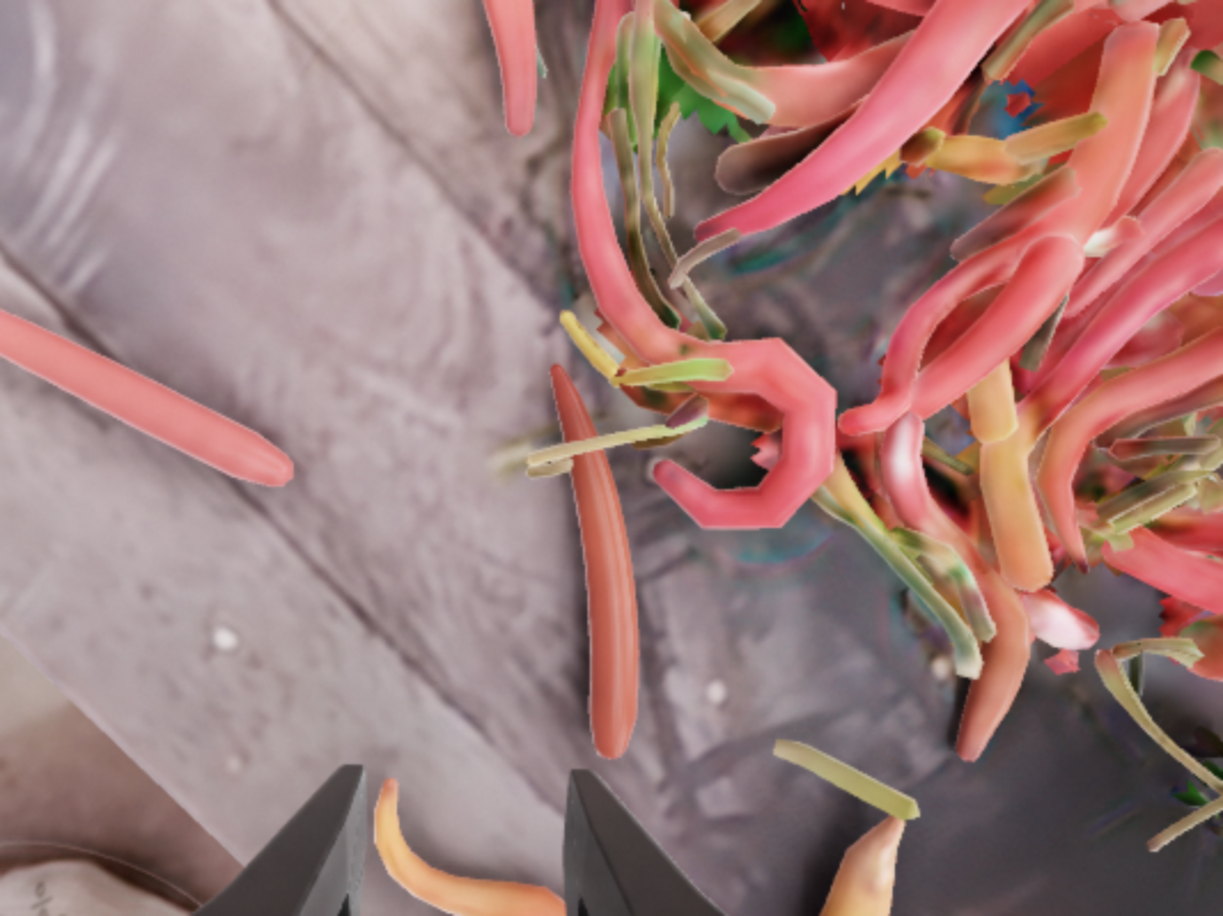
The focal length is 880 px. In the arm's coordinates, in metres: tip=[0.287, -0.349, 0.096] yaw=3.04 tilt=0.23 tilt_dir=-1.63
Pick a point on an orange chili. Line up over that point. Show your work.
Orange chili: pixel (492, 901)
Spot straight below the gripper: (471, 674)
Offset right in the picture ≈ 0.004 m
Offset up in the picture ≈ -0.039 m
Picture right, in the arm's axes = (cos(yaw), sin(yaw)) = (cos(3.04), sin(3.04)) = (-0.995, 0.101)
Picture up, in the arm's axes = (-sin(yaw), cos(yaw)) = (-0.101, -0.995)
Move = offset right × picture right + offset up × picture up = 0.004 × (-0.995, 0.101) + (-0.039) × (-0.101, -0.995) = (0.000, 0.039) m
Target = tip + move = (0.287, -0.349) + (0.000, 0.039) = (0.287, -0.310) m
Length of the move = √(0.000² + 0.039²) = 0.039 m
Lined up before moving (within 0.02 m)? 0.039 ≥ 0.02, so no
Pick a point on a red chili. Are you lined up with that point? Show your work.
Red chili: pixel (606, 671)
Spot straight below the gripper: (471, 674)
Offset right in the picture ≈ 0.023 m
Offset up in the picture ≈ 0.004 m
Picture right, in the arm's axes = (cos(yaw), sin(yaw)) = (cos(3.04), sin(3.04)) = (-0.995, 0.101)
Picture up, in the arm's axes = (-sin(yaw), cos(yaw)) = (-0.101, -0.995)
Move = offset right × picture right + offset up × picture up = 0.023 × (-0.995, 0.101) + 0.004 × (-0.101, -0.995) = (-0.023, -0.002) m
Target = tip + move = (0.287, -0.349) + (-0.023, -0.002) = (0.264, -0.351) m
Length of the move = √((-0.023)² + (-0.002)²) = 0.023 m
Lined up (within 0.02 m)? 0.023 ≥ 0.02, so no
